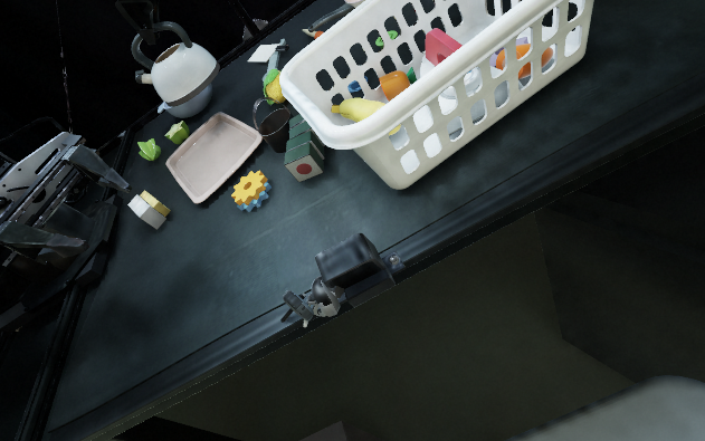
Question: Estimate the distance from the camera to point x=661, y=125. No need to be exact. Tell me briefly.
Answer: About 30 cm.

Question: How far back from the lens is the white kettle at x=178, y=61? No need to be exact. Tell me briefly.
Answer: Roughly 51 cm from the viewpoint.

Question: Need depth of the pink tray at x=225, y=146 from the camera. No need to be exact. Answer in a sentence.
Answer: It's about 57 cm away.

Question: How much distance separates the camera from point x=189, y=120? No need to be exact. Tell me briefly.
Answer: Somewhere near 73 cm.

